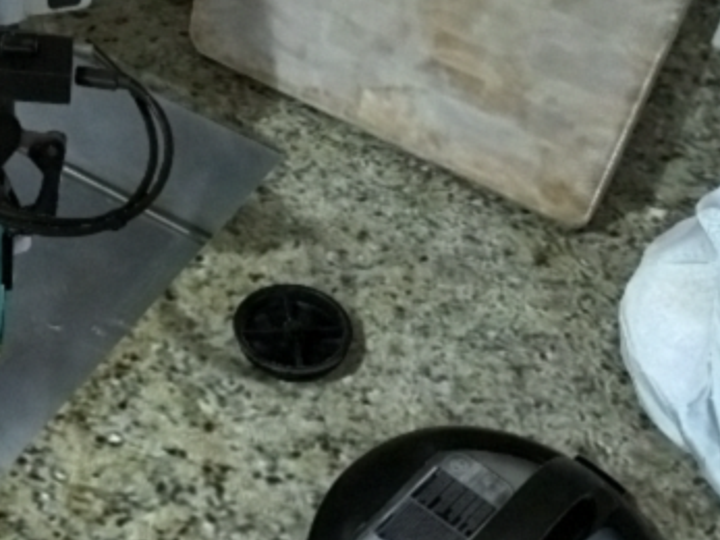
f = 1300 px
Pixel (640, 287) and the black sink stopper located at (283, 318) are 24.9 cm apart.
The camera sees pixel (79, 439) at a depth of 83.1 cm.
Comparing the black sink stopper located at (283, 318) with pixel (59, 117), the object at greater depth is pixel (59, 117).
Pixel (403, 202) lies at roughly 103.5 cm from the camera.
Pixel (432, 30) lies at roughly 99.7 cm from the camera.
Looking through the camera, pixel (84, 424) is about 83.9 cm away.
